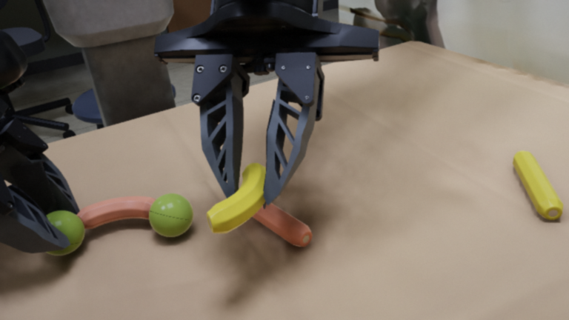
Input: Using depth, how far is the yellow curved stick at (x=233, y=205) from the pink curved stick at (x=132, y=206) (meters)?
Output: 0.142 m.
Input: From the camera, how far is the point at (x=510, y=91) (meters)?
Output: 0.567 m.
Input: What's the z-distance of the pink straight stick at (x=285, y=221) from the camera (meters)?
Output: 0.353 m.
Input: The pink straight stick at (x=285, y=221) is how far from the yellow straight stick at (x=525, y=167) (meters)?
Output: 0.209 m.
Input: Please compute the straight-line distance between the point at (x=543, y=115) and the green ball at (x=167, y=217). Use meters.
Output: 0.407 m.
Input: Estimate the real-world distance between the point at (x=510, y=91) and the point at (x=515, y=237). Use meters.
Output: 0.284 m.
